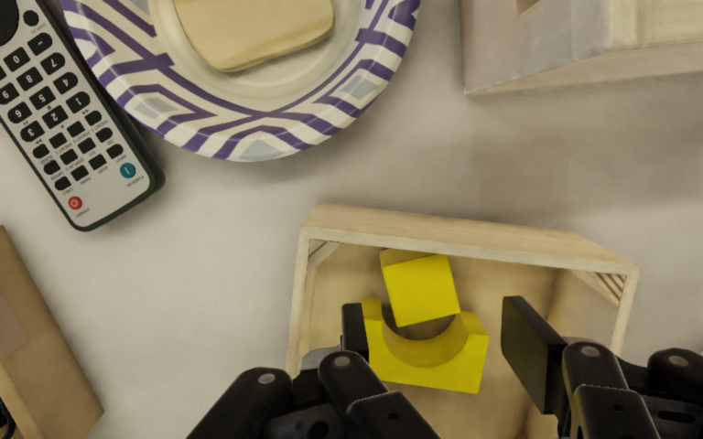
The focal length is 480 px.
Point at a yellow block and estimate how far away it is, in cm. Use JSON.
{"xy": [394, 359], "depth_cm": 22.1}
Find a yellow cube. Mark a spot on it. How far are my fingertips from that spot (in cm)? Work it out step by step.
Where the fingertips would meet: at (430, 319), depth ≈ 16.8 cm
Yellow cube: at (428, 294), depth ≈ 21.5 cm
Ahead = object depth − fingertip depth = 21.5 − 16.8 = 4.7 cm
Right of the fingertips ≈ 0.7 cm
Down from the fingertips ≈ -0.2 cm
Distance = √(ahead² + right² + down²) = √(4.7² + 0.7² + (-0.2)²) = 4.8 cm
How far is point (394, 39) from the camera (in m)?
0.19
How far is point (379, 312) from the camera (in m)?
0.23
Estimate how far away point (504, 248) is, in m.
0.18
